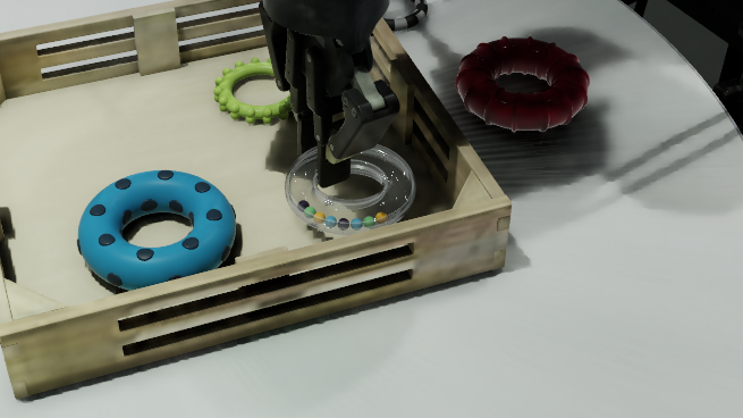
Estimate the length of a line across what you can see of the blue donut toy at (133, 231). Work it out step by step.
Physical size ≈ 9.7 cm
Edge pixels: (77, 246), (233, 207)
Size in pixels = √((233 - 77)² + (246 - 207)²) = 161 px
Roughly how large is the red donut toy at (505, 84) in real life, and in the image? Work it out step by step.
Physical size ≈ 9.6 cm
Edge pixels: (454, 84), (589, 84)
Size in pixels = 589 - 454 = 135 px
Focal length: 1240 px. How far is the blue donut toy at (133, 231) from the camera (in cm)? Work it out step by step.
Distance = focal length × physical size / size in pixels = 1240 × 9.7 / 161 = 74.7 cm
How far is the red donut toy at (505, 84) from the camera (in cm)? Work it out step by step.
Distance = focal length × physical size / size in pixels = 1240 × 9.6 / 135 = 88.2 cm
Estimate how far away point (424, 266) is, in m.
0.74
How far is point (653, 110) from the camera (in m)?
0.89
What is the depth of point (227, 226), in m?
0.76
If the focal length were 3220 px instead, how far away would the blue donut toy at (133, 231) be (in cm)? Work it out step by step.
Distance = focal length × physical size / size in pixels = 3220 × 9.7 / 161 = 194.0 cm
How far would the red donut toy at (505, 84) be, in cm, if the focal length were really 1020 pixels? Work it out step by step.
Distance = focal length × physical size / size in pixels = 1020 × 9.6 / 135 = 72.5 cm
